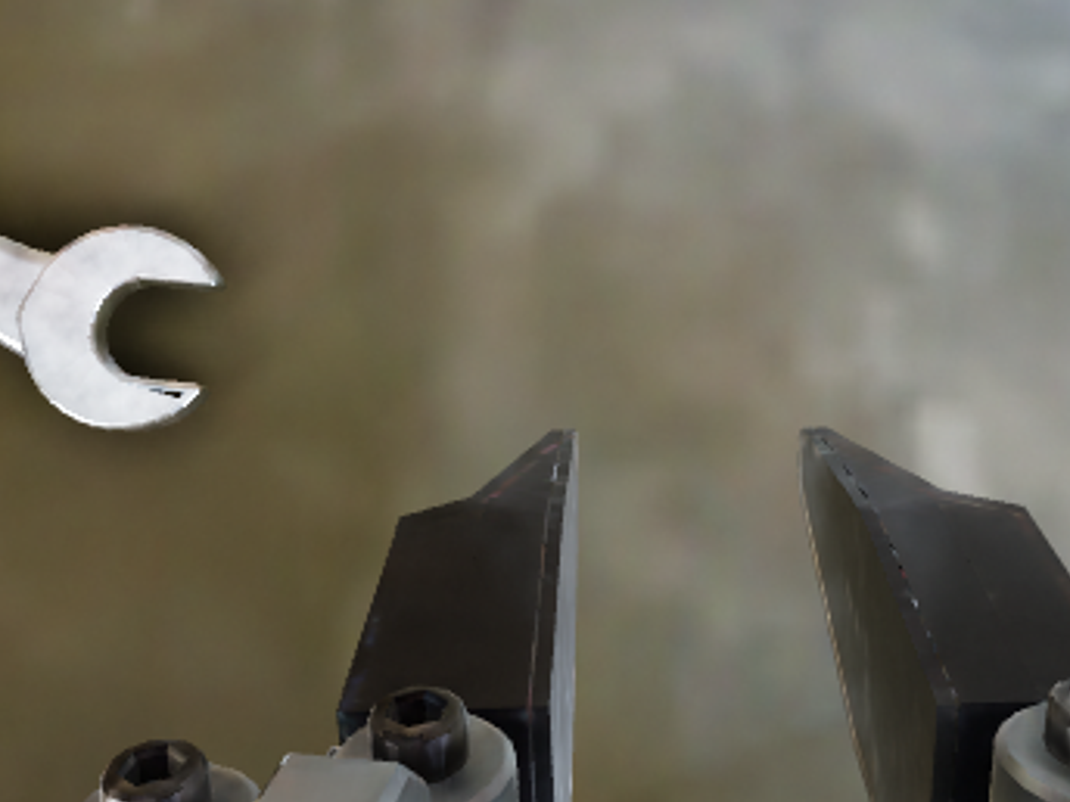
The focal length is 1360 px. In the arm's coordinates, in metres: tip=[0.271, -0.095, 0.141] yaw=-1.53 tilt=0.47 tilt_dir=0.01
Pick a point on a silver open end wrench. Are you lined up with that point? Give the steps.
Silver open end wrench: pixel (63, 337)
Spot straight below the gripper: (654, 486)
Error right in the picture ~ -0.095 m
Error up in the picture ~ 0.026 m
Picture right, in the arm's axes = (cos(yaw), sin(yaw)) = (cos(-1.53), sin(-1.53)) = (0.041, -0.999)
Picture up, in the arm's axes = (-sin(yaw), cos(yaw)) = (0.999, 0.041)
Move = error right * picture right + error up * picture up = -0.095 * (0.041, -0.999) + 0.026 * (0.999, 0.041) = (0.022, 0.096) m
Goal = tip + move = (0.271, -0.095) + (0.022, 0.096) = (0.293, 0.001) m
Length of the move = sqrt(0.022**2 + 0.096**2) = 0.098 m
Lined up (within 0.02 m)? 0.098 >= 0.02, so no
